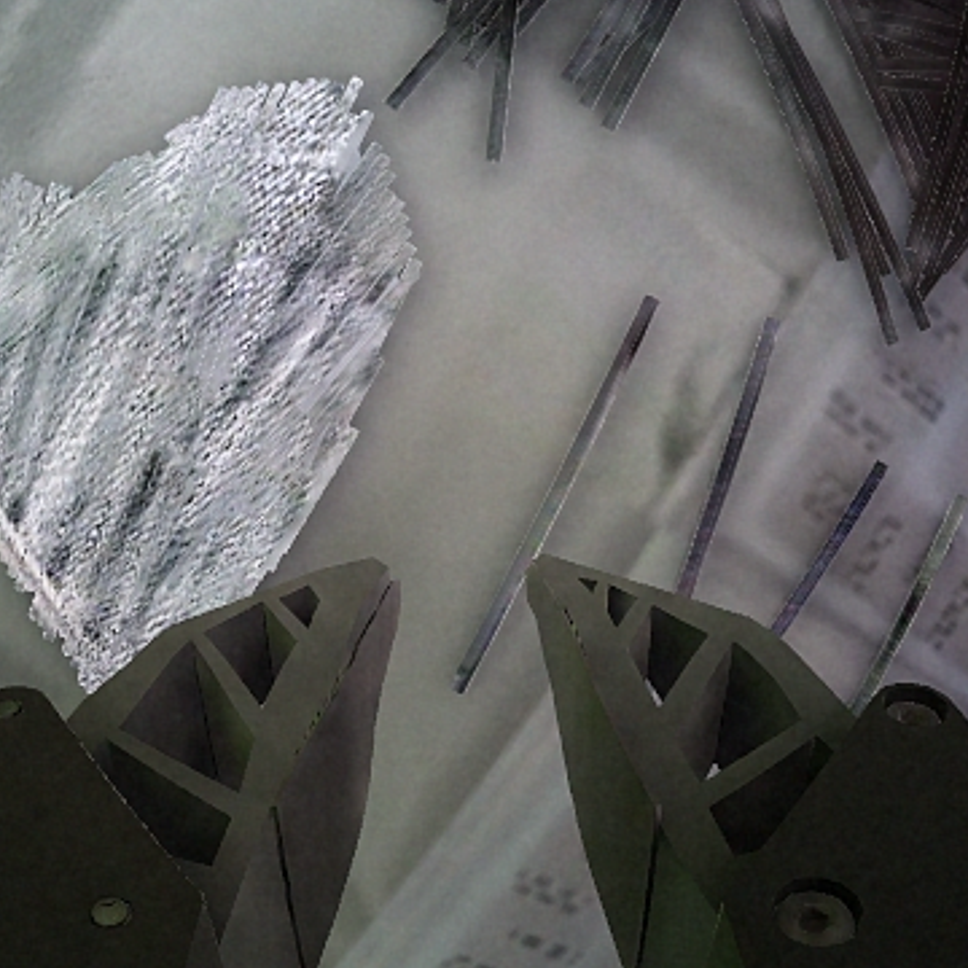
What's the spacing between the jaw tips and the rod near (557,488) in inches? Just the number.
=> 3.8
how far till the fingertips are even with the spot at pixel (926,1)
Give it in inches. Just the number.
=> 4.9
Is the gripper pointing at the spot at pixel (326,122) tightly enough, meaning within 1 inch? (Y/N)
=> N
depth from camera for the spot at pixel (326,122)
Give it in inches. Just the number.
=> 8.3
how much to move the arm left or right and up or down so it lines up with the spot at pixel (299,383)
Give it in inches. Just the number. Positive means right and up.
=> -1.6, 0.2
